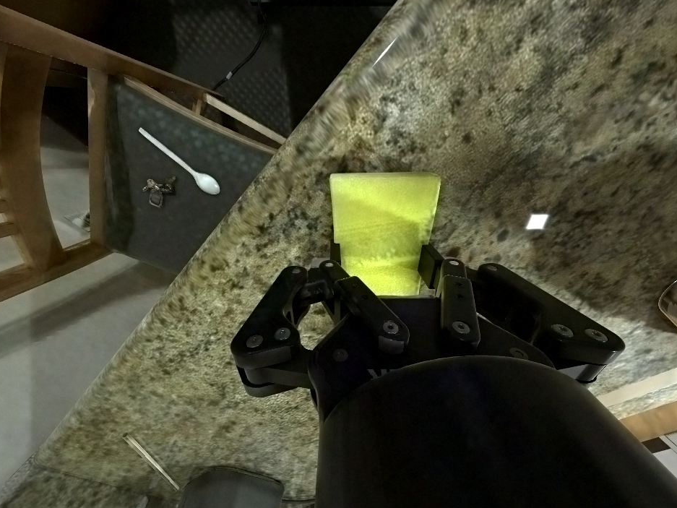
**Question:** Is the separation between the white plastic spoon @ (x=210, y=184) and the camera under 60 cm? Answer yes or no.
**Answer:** Yes

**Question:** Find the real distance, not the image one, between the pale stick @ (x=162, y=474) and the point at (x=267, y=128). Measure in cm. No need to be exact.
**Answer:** 92 cm

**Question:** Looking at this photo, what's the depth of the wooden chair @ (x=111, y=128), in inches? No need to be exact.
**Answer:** 17 in

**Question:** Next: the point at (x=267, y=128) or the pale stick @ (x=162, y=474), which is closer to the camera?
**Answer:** The pale stick @ (x=162, y=474)

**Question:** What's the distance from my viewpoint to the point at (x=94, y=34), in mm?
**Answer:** 812 mm

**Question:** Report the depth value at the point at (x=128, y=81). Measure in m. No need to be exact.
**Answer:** 0.43 m

